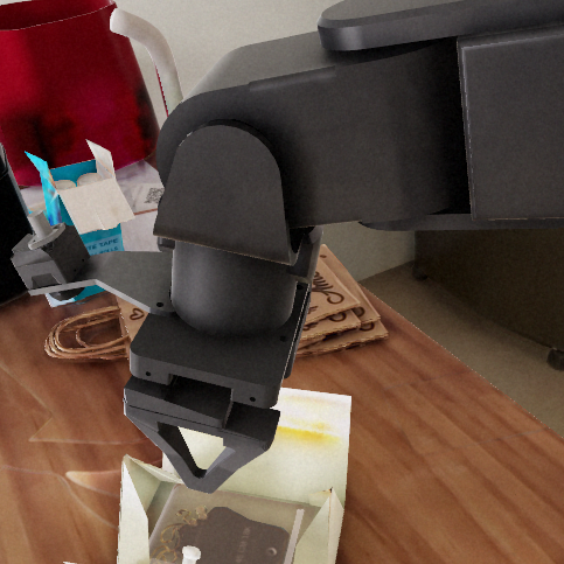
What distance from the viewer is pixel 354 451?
1.572ft

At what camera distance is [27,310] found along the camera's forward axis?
0.644 metres

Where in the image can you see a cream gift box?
[307, 444]

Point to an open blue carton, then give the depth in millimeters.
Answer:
(91, 220), 594 millimeters

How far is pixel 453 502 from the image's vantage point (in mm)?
440

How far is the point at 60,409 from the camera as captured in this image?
0.526 meters

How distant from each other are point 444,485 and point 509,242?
4.788 feet

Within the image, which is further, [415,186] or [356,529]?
[356,529]

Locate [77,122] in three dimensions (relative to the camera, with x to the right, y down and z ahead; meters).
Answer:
(-0.259, -0.203, 0.841)

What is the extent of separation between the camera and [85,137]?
2.802ft

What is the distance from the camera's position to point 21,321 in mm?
628

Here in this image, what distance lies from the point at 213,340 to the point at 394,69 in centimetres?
13.4

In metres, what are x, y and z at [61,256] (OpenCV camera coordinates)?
(-0.102, -0.012, 0.307)

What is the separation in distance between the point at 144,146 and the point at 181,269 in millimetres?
686

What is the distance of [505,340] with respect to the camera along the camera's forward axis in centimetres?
196.5

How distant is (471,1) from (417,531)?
0.327 meters

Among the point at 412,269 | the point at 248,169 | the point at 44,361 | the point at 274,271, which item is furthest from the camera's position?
the point at 412,269

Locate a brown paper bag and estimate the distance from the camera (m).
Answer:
[320,328], 0.575 m

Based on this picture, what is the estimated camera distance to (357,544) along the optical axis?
0.416 meters

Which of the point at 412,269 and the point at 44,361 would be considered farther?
the point at 412,269
